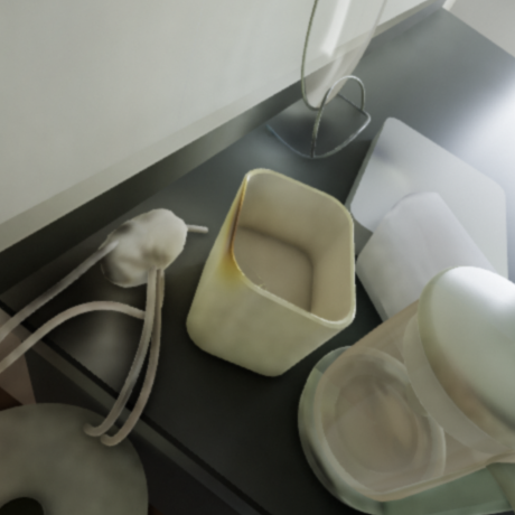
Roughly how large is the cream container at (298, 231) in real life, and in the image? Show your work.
Actual span: about 18.1 cm
Edges: (246, 368), (322, 191)
Span in the image = sqrt((322 - 246)^2 + (368 - 191)^2) = 193 px
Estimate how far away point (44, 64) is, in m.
0.269
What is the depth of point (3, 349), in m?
0.456
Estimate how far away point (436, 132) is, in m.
0.907
